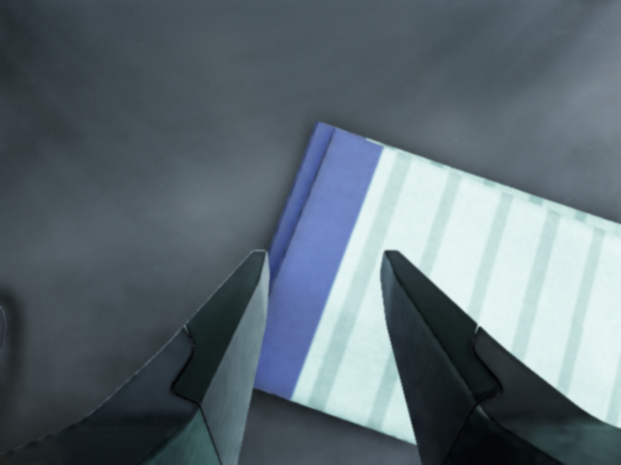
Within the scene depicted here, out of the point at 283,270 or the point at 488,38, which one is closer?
the point at 283,270

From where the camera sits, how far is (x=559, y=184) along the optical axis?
183 millimetres

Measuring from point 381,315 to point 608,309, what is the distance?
4.54 inches

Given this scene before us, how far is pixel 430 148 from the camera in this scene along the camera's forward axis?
0.173 m

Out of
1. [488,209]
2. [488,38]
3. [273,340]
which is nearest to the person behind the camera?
[273,340]

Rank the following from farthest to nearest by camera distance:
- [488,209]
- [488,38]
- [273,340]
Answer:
[488,38] → [488,209] → [273,340]

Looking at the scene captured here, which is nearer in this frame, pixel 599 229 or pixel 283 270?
pixel 283 270

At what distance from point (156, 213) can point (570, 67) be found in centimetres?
23.1

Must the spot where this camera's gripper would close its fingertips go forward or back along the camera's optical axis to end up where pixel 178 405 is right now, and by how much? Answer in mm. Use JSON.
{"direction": "back", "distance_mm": 51}

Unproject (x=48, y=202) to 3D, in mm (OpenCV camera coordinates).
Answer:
(-108, -12, 143)

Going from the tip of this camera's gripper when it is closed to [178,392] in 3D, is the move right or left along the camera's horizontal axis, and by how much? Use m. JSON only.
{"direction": "left", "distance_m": 0.026}

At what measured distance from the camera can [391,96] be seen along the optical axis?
0.568 ft

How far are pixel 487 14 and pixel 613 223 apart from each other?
0.130 m

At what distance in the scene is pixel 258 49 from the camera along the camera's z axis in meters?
0.165

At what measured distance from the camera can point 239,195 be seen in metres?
0.155

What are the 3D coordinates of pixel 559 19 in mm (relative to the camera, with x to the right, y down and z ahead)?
(141, -120, 195)

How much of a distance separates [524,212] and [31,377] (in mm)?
224

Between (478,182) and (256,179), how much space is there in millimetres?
105

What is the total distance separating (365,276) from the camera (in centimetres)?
15.0

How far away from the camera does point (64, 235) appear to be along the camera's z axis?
0.142 metres

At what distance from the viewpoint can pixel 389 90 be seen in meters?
0.173

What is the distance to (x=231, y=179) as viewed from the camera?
0.511 ft

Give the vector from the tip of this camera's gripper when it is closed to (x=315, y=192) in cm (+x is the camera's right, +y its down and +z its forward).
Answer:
(-0.2, -2.7, 4.7)

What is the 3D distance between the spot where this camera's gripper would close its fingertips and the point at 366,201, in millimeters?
59

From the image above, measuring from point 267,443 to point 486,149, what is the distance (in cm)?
17.4

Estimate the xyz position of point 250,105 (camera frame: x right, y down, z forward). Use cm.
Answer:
(-2.8, -5.9, 16.1)
